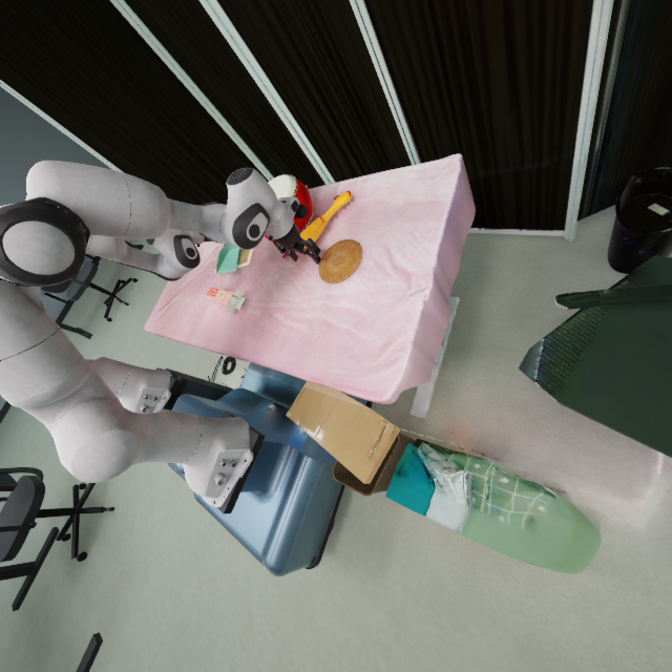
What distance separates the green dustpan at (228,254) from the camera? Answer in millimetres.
1239 millimetres.
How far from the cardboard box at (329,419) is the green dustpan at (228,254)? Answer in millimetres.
796 millimetres.
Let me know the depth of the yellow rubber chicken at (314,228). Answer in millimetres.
960 millimetres.
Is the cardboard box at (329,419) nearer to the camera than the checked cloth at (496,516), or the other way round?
The checked cloth.
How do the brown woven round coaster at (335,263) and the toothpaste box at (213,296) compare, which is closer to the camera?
The brown woven round coaster.
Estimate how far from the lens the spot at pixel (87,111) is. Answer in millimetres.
1307 millimetres.
